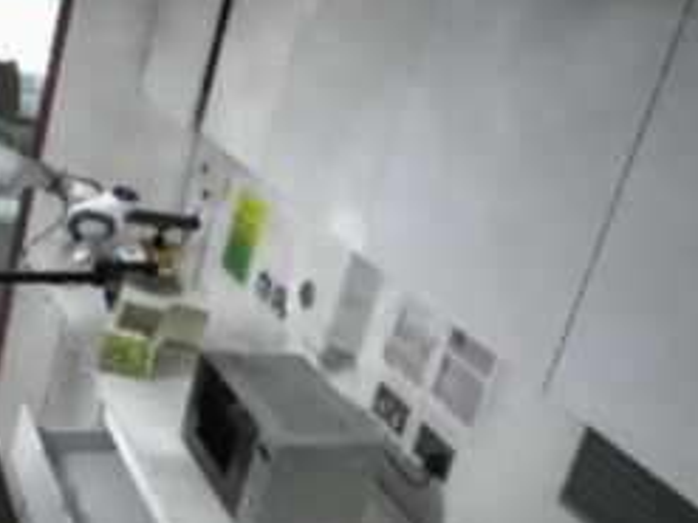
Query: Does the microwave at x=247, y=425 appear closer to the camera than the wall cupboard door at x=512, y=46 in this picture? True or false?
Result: false
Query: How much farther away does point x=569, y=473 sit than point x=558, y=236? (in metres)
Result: 0.31 meters
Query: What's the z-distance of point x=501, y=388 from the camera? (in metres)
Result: 2.05 meters
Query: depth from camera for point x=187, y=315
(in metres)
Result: 2.81 meters
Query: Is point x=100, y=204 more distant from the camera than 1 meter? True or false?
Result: true
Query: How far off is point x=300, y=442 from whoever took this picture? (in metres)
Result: 1.97 meters
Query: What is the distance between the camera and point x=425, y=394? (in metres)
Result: 2.27 meters
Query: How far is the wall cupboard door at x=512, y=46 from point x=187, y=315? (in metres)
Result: 1.48 meters
